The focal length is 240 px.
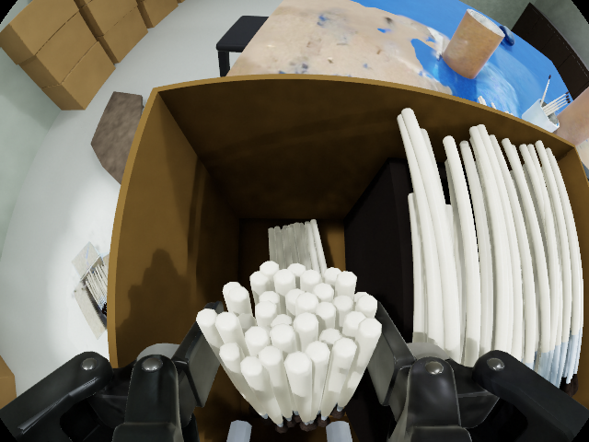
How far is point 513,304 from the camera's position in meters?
0.081

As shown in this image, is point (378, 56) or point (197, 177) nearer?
point (197, 177)

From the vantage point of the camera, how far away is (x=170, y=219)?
0.115 m

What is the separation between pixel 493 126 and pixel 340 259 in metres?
0.215

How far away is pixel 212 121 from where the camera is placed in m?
0.117

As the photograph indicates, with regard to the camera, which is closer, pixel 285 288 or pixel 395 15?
pixel 285 288

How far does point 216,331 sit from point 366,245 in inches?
6.39

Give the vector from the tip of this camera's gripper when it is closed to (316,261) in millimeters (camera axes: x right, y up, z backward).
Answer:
(22, 0, -147)

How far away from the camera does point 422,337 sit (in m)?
0.104

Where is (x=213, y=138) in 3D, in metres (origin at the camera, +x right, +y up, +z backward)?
(-0.048, 0.048, -0.132)

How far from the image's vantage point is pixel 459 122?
108mm

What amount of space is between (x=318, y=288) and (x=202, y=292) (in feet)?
0.379

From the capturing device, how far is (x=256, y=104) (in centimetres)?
10.7

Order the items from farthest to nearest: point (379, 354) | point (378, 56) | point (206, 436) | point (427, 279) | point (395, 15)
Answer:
point (395, 15)
point (378, 56)
point (206, 436)
point (427, 279)
point (379, 354)

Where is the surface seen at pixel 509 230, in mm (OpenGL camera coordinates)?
(108, -5, -89)

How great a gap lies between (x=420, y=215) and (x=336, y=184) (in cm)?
10.8

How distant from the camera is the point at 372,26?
433 millimetres

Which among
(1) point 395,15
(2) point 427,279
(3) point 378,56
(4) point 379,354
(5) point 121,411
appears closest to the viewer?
(5) point 121,411

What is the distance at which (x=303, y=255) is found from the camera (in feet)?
0.787

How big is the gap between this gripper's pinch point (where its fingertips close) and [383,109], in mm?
107

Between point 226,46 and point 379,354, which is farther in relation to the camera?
point 226,46

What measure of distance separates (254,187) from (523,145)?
21.5 centimetres

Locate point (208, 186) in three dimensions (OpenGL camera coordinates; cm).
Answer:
(-6.5, 2.6, -17.5)

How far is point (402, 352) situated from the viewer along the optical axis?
2.20 inches

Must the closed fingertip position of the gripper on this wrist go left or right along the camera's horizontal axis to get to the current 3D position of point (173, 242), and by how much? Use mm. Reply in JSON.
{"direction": "left", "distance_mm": 63}

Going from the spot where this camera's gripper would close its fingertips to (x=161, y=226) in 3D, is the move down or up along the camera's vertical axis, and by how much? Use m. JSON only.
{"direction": "up", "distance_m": 0.038}

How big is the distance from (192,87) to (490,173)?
0.154 m
